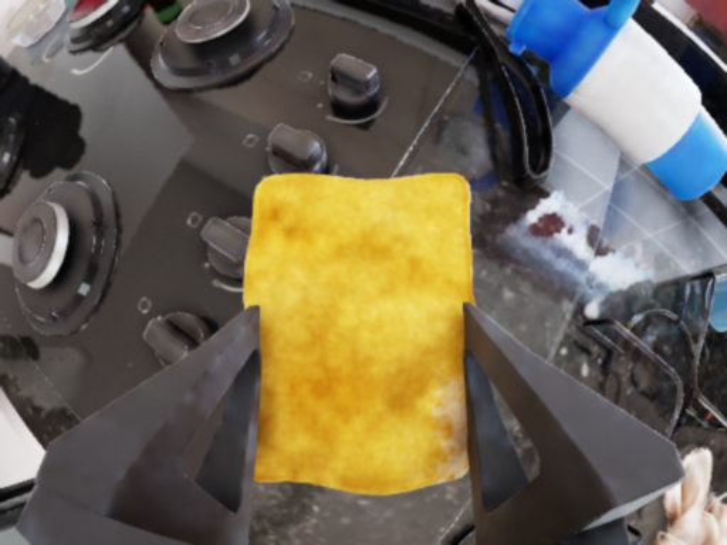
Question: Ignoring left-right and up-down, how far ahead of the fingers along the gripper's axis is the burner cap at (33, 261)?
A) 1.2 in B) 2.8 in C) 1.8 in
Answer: B

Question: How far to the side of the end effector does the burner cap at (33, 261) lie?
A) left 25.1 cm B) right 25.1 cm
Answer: A

